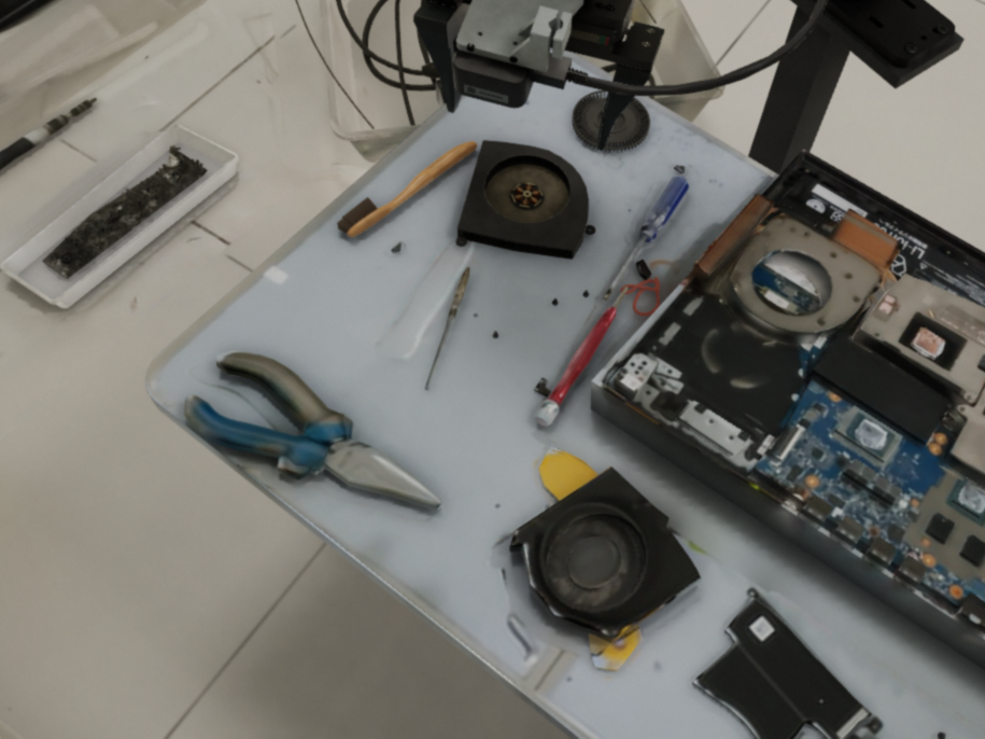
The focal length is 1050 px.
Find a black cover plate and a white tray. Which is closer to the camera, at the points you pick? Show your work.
Black cover plate: at (783, 669), depth ≈ 58.8 cm
White tray: at (222, 158), depth ≈ 105.9 cm
Compare the depths: 58.8 < 105.9
Closer to the camera: black cover plate
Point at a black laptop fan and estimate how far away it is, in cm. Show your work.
Location: (510, 207)
Edge pixels: (468, 192), (588, 206)
Apparent size = √((588 − 468)² + (206 − 192)²) = 121 px
True size ≈ 8.5 cm
Distance = focal length × true size ÷ apparent size = 1050 × 8.5 ÷ 121 = 73.8 cm
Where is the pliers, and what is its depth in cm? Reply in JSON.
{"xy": [323, 437], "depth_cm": 62.4}
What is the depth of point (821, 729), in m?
0.572
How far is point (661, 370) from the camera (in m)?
0.651
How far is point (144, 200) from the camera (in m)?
1.025
